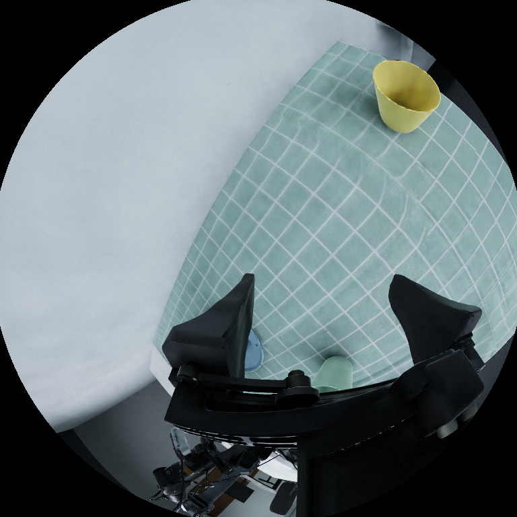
The sideways correction needed to align the end effector with the yellow cup seen at (400, 107) is 3.2 in right.
Measured along the approach axis, the fingertips are short of the yellow cup seen at (400, 107) by 2.3 in.
Relative to the gripper, pixel (290, 252) is on the left.
To line the gripper up with pixel (209, 233), it needs to move 6.6 in left.
